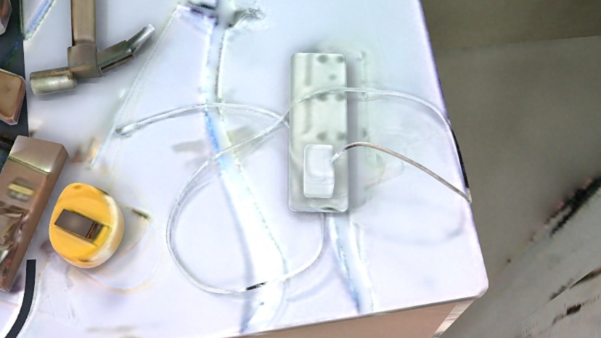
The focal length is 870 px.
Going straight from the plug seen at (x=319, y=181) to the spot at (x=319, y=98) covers 0.102 m.
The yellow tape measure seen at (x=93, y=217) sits 0.727 m from the camera.
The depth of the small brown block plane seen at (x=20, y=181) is 0.740 m.
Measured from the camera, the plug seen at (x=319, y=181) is 0.706 m away.
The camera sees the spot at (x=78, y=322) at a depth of 0.728 m.
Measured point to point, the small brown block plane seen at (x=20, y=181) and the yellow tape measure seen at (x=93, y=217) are 0.072 m apart.
